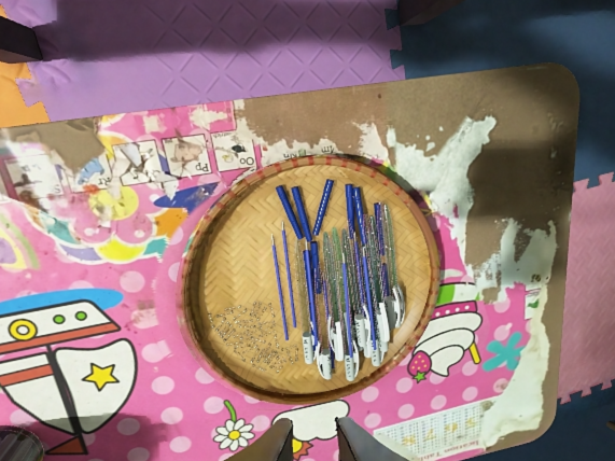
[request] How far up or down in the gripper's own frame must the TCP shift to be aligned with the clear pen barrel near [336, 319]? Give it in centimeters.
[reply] 3.0 centimetres down
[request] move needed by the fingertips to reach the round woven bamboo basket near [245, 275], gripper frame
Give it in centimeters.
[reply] 7.0 centimetres to the left, 1.7 centimetres up, 21.0 centimetres forward
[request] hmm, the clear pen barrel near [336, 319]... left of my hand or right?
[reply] right
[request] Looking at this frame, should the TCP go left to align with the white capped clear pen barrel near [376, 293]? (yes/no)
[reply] no
